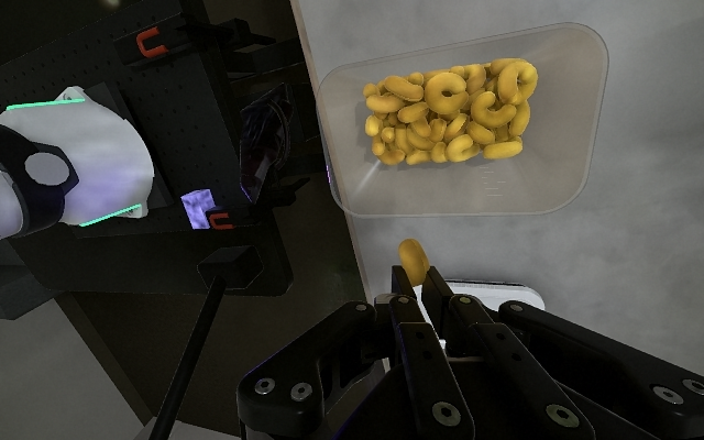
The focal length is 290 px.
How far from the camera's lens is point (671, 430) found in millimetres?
71

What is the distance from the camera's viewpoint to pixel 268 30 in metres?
1.034

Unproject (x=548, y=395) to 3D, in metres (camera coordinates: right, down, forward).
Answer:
(0.047, 0.042, 0.069)

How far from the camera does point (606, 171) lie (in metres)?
0.286

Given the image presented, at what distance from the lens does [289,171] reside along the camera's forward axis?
1134mm

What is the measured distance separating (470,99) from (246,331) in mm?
1929

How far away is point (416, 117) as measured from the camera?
261mm

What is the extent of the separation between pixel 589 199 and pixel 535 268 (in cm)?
9.6

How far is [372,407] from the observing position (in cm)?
7.3

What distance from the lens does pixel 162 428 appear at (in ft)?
1.170

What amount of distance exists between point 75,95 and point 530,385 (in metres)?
0.547

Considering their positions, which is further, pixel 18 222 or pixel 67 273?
pixel 67 273

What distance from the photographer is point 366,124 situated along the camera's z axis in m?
0.282

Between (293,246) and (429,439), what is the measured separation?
4.605 feet

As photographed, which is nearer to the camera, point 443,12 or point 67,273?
point 443,12

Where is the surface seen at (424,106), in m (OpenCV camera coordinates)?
(0.064, -0.102, 0.260)

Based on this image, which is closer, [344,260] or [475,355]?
[475,355]
